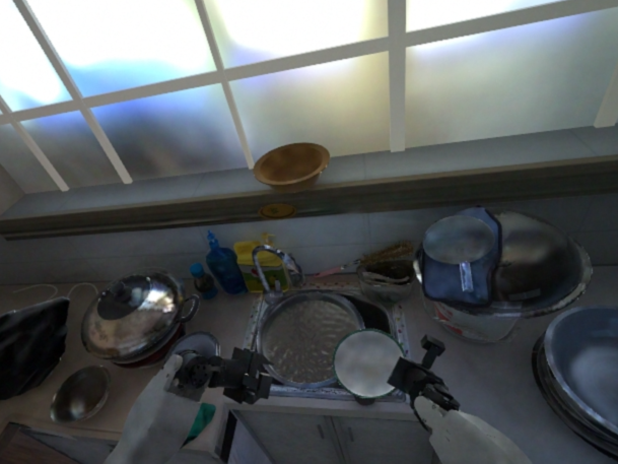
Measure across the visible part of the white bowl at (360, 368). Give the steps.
Physical span ≈ 18.4 cm
Opposite edges: (357, 396), (376, 329)
Span in the image = √((376 − 357)² + (396 − 329)²) = 70 px
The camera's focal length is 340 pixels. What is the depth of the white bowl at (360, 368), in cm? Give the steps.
Distance from the camera = focal length × physical span / span in the image = 340 × 18.4 / 70 = 89.4 cm
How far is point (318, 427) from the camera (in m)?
1.041
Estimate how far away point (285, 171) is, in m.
1.148
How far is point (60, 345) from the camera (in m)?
1.154
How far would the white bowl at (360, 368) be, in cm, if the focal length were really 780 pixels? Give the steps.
Distance from the camera = focal length × physical span / span in the image = 780 × 18.4 / 70 = 205.0 cm
